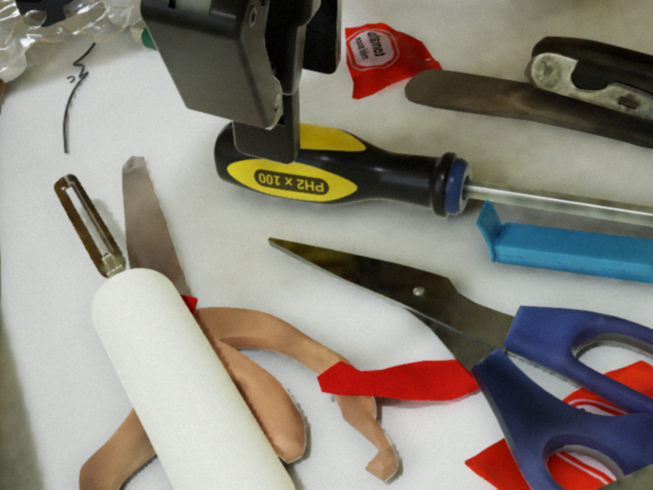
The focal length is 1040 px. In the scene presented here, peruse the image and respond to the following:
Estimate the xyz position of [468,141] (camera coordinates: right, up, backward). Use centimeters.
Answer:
(5.5, 4.0, -40.6)

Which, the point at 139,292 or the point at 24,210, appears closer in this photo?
the point at 139,292

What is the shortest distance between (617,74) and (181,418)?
20.9 centimetres

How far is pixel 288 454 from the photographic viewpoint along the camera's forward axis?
29.9 cm

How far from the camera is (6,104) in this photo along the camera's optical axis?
0.48 meters

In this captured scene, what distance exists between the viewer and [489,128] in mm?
410

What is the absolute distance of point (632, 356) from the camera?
1.029ft

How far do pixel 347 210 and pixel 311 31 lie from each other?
0.221ft

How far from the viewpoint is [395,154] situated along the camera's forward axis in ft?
1.22

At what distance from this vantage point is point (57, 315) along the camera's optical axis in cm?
36.9

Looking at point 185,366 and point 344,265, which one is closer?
point 185,366

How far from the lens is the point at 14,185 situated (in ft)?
1.42

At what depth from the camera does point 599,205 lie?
35.0 cm

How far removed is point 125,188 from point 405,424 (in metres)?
0.17

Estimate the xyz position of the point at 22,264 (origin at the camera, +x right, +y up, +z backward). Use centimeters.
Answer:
(-11.5, -0.8, -39.3)

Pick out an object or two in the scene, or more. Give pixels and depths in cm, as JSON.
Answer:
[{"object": "sauce sachet", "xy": [380, 49], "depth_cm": 46.1}, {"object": "scissors", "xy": [553, 421], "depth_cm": 28.7}]

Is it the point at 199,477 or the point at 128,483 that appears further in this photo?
the point at 128,483

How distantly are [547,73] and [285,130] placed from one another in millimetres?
125
